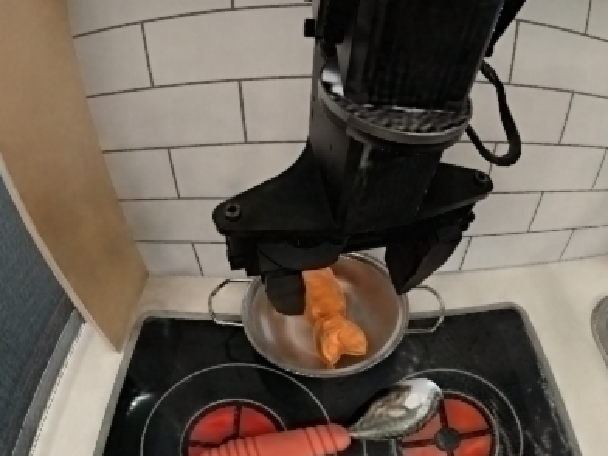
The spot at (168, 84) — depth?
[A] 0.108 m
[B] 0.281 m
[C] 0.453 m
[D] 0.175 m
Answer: D
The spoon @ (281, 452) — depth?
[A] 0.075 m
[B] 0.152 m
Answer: B
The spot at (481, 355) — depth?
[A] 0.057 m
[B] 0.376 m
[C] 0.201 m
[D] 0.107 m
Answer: C
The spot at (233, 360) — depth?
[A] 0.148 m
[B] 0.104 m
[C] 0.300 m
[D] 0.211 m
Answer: D
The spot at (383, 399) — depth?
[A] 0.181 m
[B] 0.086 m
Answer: A
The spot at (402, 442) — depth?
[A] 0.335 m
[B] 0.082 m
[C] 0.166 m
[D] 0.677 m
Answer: C
